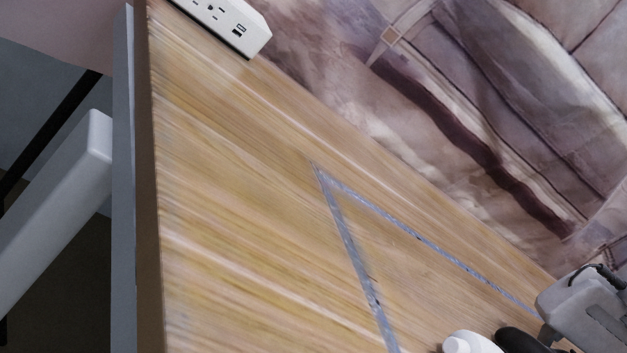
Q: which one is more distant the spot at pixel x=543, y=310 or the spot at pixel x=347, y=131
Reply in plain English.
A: That would be the spot at pixel x=347, y=131.
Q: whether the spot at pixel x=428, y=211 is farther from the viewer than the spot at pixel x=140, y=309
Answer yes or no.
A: yes
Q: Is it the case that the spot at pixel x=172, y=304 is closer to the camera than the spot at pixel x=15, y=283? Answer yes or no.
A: yes
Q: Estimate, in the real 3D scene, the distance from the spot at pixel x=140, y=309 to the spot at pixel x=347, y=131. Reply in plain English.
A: Approximately 24.6 inches.
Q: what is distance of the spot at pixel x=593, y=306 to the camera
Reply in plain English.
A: The depth is 27.2 inches.
